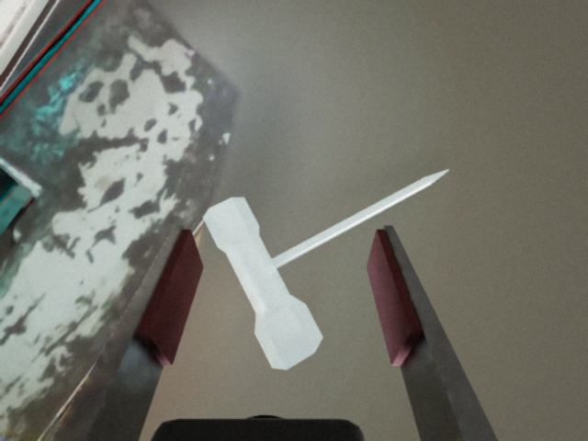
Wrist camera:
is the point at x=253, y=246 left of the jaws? yep
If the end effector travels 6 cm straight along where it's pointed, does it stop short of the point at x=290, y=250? nope
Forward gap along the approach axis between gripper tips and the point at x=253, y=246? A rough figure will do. 2 cm
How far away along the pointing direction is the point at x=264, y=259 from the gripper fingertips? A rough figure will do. 2 cm
